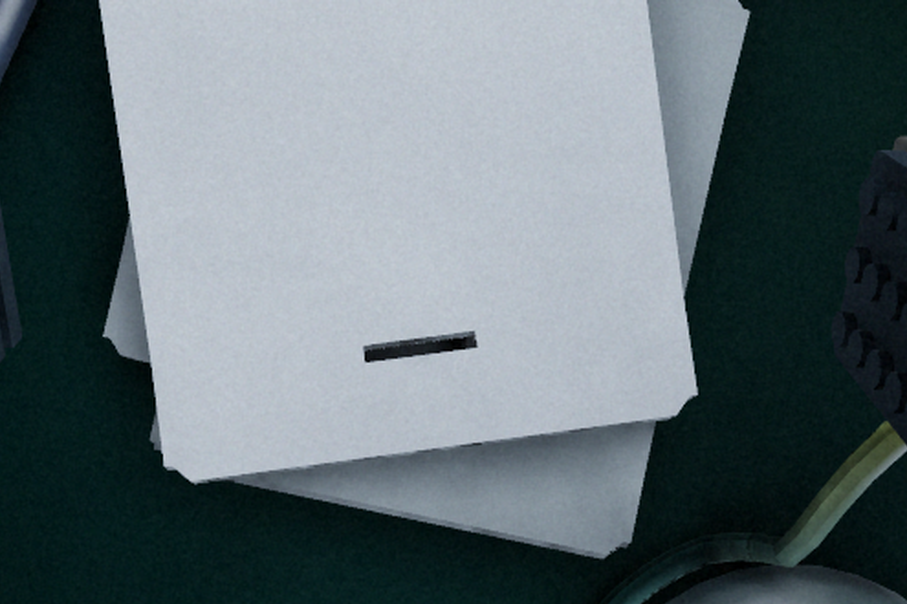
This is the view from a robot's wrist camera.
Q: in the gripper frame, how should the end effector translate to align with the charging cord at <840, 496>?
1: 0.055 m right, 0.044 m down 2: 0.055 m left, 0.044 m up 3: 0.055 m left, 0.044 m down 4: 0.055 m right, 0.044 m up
1: 0.055 m right, 0.044 m down
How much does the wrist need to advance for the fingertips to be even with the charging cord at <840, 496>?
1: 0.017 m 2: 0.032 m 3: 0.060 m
1: 0.017 m
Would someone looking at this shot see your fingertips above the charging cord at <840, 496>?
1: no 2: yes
2: yes
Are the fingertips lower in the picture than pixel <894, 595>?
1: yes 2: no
2: no
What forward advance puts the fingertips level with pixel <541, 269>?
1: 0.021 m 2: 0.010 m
1: 0.021 m
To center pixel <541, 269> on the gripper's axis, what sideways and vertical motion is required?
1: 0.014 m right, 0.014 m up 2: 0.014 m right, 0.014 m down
2: 0.014 m right, 0.014 m down
